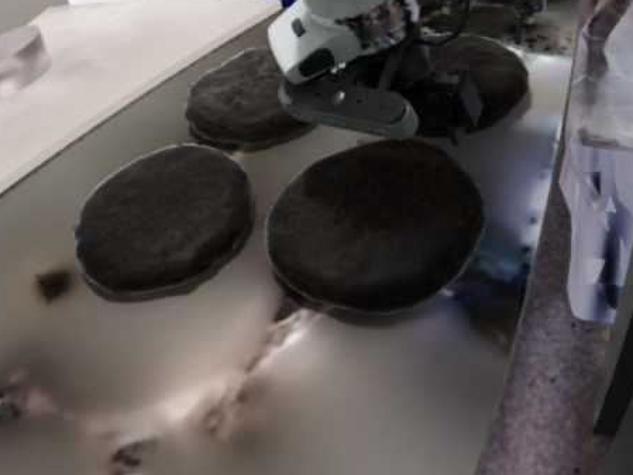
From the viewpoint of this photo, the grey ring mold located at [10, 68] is 946mm away.
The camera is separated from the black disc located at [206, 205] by 608mm.
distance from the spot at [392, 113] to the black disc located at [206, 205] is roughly 229mm
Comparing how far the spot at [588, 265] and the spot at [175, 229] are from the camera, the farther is the spot at [588, 265].
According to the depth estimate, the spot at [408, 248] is 506mm from the camera.
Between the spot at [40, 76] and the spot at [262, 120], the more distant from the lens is the spot at [40, 76].
